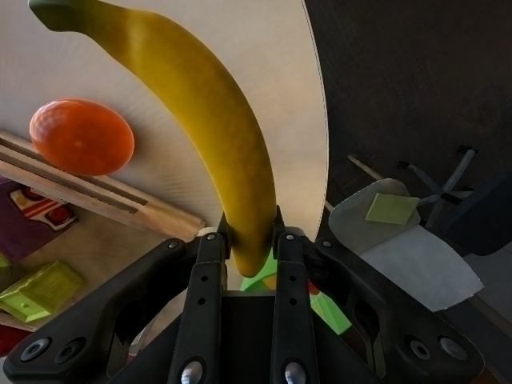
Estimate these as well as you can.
How far from the tips of my gripper is the lime green block at 33,293?
A. 337 mm B. 201 mm C. 564 mm D. 944 mm
=> A. 337 mm
right shift needed to reach the orange at 94,145?
A. Yes B. No
=> B. No
How much approach distance remains between the fingertips and the orange at 94,145?
A. 60 mm B. 12 mm C. 27 mm D. 6 mm
=> C. 27 mm
